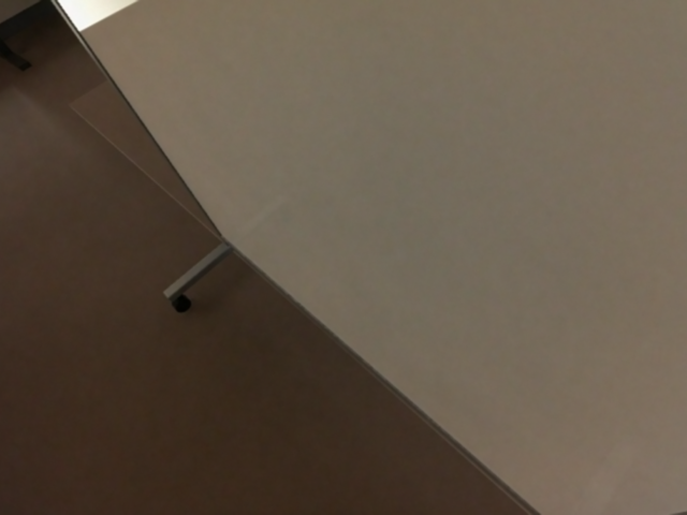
### From where this photo was taken, how far away is the point at <558, 504>? Round it.
68 centimetres

### Could you estimate how far the point at <498, 151> is from the camera? Round it.
25 centimetres

### From the camera, how far is the point at <669, 504>? Round it.
40 centimetres

### Please determine whether the point at <327, 283> is closer to the camera than the point at <303, 99>. Write 1 for yes and 0 for no.
0

### Depth of the point at <176, 65> from the viewer? Round it.
57 centimetres

